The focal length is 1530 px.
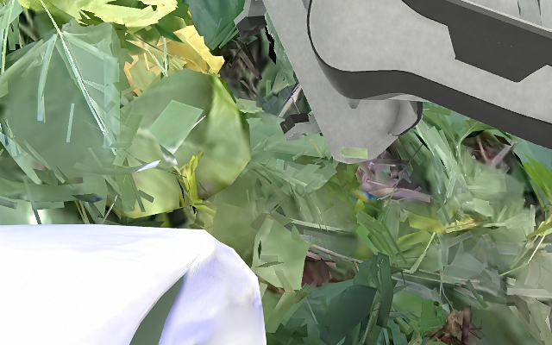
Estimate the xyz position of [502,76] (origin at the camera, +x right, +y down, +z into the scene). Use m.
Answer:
(0.126, -0.054, 0.851)

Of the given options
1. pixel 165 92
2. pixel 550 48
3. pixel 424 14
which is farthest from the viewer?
pixel 165 92

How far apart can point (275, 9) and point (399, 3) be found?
25.9 cm

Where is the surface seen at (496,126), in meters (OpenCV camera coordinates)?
(0.124, -0.026, 0.861)

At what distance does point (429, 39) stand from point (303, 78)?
0.26m

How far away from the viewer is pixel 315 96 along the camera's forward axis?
44.45 inches

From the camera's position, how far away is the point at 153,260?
936 mm

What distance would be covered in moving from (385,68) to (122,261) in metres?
0.20

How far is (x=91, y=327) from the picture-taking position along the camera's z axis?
88.9 centimetres

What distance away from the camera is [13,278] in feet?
2.88

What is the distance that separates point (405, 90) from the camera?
35.65 inches

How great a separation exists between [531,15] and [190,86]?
0.36 metres

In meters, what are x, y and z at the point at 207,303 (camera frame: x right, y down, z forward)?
(-0.041, 0.079, 0.920)

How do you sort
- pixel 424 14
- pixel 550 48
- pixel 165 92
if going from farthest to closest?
pixel 165 92 > pixel 424 14 > pixel 550 48

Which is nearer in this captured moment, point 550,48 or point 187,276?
point 550,48

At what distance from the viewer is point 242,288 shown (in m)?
0.95

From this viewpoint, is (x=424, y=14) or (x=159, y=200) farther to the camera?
(x=159, y=200)

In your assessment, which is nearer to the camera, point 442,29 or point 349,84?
point 442,29

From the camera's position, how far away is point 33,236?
936mm

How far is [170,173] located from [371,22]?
0.40m

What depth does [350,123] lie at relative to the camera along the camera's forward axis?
1.11 metres

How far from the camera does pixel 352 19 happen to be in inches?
36.11

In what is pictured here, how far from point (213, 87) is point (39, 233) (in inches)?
13.22
